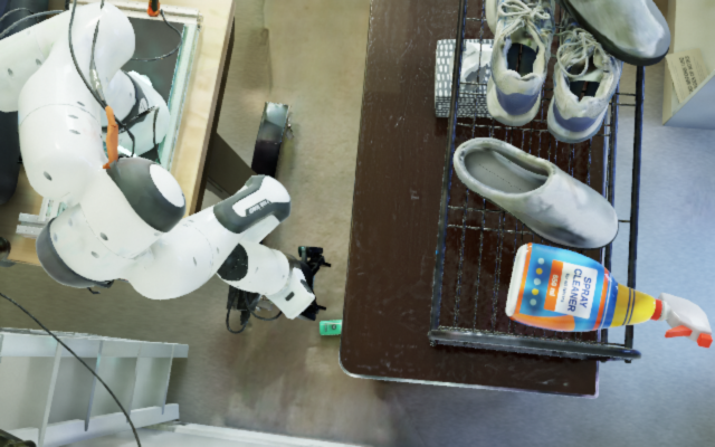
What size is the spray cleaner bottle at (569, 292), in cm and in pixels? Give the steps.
Physical span ≈ 20.4 cm
Edges: (510, 280), (654, 309)
Apparent span = √((654 - 510)² + (309 - 280)²) = 147 px
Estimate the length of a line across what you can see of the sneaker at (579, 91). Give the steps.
Physical span ≈ 16.2 cm
Edges: (569, 142), (591, 34)
Apparent span = √((591 - 569)² + (142 - 34)²) = 110 px
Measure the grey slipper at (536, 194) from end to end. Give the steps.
Physical span ≈ 26.5 cm
Edges: (459, 145), (611, 242)
Apparent span = √((611 - 459)² + (242 - 145)²) = 180 px
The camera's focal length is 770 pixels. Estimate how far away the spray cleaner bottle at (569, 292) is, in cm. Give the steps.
Depth = focal length · physical span / apparent span = 770 · 20.4 / 147 = 106.9 cm
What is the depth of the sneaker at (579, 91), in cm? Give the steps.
Depth = focal length · physical span / apparent span = 770 · 16.2 / 110 = 113.4 cm
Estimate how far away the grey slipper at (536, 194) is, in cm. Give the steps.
Depth = focal length · physical span / apparent span = 770 · 26.5 / 180 = 113.4 cm
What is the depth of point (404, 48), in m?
1.59
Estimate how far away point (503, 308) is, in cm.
147.3
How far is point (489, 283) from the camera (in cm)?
148.4
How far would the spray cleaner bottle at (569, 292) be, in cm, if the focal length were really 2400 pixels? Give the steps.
Depth = focal length · physical span / apparent span = 2400 · 20.4 / 147 = 333.1 cm
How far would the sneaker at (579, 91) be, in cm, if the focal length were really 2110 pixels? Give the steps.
Depth = focal length · physical span / apparent span = 2110 · 16.2 / 110 = 310.7 cm
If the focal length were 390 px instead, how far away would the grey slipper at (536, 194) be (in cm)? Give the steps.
Depth = focal length · physical span / apparent span = 390 · 26.5 / 180 = 57.4 cm
